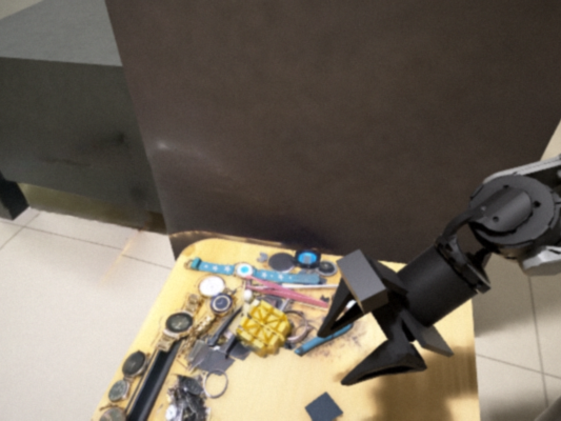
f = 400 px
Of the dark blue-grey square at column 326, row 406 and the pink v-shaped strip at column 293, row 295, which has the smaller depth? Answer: The dark blue-grey square.
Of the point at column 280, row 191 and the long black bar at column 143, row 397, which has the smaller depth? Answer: The long black bar at column 143, row 397.
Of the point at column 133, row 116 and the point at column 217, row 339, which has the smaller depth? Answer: The point at column 217, row 339.
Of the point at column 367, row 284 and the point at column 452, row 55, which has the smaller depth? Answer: The point at column 367, row 284.
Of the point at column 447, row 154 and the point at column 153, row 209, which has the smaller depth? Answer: The point at column 447, row 154.
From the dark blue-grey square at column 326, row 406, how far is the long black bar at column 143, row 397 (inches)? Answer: 8.8 inches.
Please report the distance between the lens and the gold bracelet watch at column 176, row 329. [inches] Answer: 21.2 inches.
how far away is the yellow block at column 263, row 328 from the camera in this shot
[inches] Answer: 20.7 inches.
